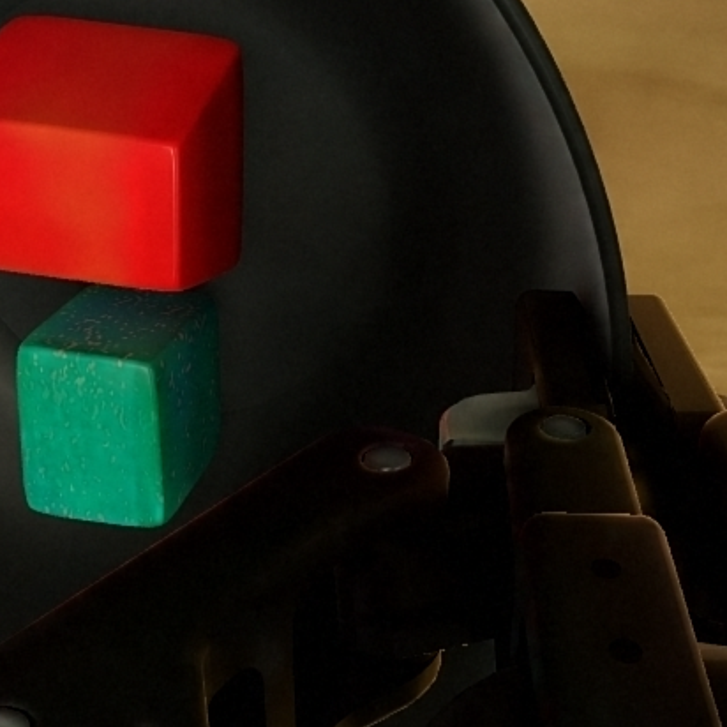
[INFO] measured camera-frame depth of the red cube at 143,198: 7 in
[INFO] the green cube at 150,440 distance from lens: 8 in
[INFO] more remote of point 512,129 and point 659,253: point 659,253
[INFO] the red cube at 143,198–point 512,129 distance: 2 in
